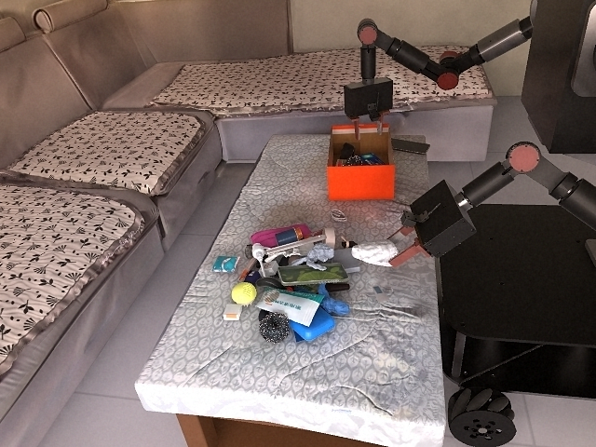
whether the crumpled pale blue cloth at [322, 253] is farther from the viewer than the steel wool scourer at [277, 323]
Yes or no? yes
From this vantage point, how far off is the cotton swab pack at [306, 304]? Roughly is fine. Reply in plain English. The cotton swab pack at [306, 304] has a depth from the camera of 38 inches.
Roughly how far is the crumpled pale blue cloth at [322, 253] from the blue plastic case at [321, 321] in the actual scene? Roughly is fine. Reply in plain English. The segment joining the crumpled pale blue cloth at [322, 253] and the blue plastic case at [321, 321] has a length of 8 inches.
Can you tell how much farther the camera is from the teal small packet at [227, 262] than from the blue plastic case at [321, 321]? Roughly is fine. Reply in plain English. Relative to the blue plastic case at [321, 321], the teal small packet at [227, 262] is further back by 8 inches.
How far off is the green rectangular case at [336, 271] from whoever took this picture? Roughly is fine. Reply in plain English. The estimated depth of the green rectangular case at [336, 271] from the camera is 43 inches.
